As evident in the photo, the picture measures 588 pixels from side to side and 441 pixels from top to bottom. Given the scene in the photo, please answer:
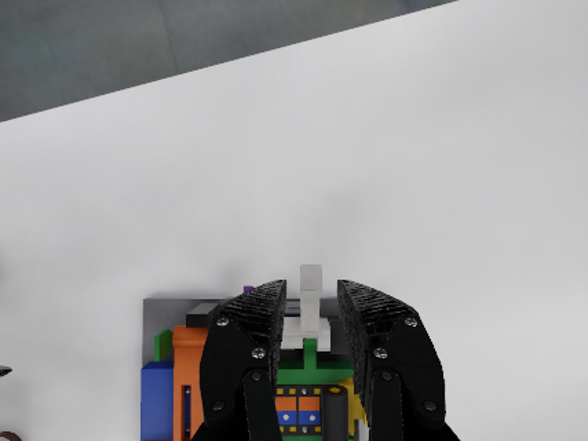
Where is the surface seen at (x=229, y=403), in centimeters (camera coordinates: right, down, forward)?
(-1.9, 5.3, 10.1)

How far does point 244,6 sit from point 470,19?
3.348ft

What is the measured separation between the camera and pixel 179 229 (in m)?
0.379

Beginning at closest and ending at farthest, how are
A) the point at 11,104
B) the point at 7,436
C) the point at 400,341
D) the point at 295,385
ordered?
the point at 400,341 < the point at 295,385 < the point at 7,436 < the point at 11,104

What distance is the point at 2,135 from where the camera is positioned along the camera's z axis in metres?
0.386

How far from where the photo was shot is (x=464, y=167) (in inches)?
14.78

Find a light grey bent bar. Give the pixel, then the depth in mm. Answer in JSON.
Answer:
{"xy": [311, 292], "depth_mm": 197}

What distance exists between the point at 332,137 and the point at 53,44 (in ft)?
4.238

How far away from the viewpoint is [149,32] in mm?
1190

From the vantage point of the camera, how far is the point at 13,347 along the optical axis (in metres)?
0.378

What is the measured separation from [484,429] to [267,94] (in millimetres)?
428

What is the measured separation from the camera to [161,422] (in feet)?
1.115

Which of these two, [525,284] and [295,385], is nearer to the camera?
[295,385]

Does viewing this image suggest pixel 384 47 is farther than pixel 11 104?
No

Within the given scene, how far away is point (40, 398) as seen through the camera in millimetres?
375

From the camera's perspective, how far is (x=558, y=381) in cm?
36.6

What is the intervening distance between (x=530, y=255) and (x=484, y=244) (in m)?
0.052

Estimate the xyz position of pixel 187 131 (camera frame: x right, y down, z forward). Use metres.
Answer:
(-0.116, -0.098, 0.383)
